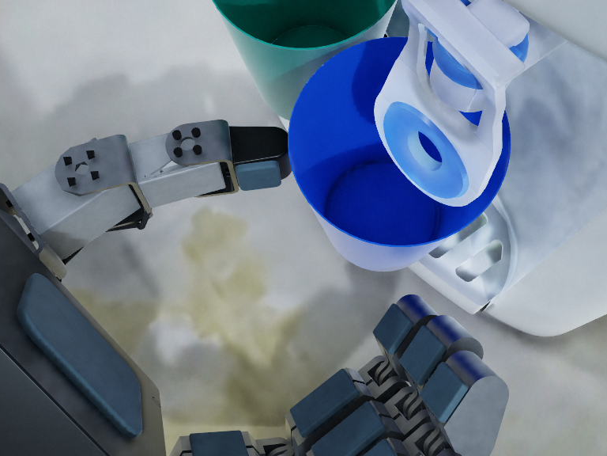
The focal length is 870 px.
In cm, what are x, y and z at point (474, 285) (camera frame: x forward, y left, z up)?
(41.2, -8.1, -2.7)

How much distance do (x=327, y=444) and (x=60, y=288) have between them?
0.122 metres

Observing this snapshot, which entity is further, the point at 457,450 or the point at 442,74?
the point at 457,450

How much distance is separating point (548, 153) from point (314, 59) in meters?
0.106

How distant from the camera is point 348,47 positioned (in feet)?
1.086

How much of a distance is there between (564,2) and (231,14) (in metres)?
0.240

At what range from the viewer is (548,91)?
13.34 inches

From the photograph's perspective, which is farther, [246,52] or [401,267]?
[401,267]

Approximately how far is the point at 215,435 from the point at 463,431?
0.118 meters

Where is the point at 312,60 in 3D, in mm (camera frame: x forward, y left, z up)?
(335, -3, 65)

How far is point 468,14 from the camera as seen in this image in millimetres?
232

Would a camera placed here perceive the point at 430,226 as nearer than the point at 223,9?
No

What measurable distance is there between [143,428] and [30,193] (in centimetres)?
11.2

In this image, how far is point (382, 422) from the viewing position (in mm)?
331

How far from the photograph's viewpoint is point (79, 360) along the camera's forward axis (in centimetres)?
28.9

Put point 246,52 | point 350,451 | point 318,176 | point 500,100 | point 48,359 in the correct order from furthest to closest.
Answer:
point 318,176 → point 246,52 → point 350,451 → point 48,359 → point 500,100

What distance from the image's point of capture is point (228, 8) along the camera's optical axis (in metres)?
0.377

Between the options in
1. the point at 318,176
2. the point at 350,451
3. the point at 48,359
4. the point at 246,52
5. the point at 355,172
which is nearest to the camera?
the point at 48,359

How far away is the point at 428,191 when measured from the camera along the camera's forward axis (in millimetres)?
305

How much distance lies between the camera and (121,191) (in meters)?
0.363

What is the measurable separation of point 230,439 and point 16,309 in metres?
0.122

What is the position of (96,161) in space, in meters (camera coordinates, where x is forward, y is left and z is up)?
(0.355, 0.086, 0.028)

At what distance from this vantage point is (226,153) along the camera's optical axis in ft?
1.172
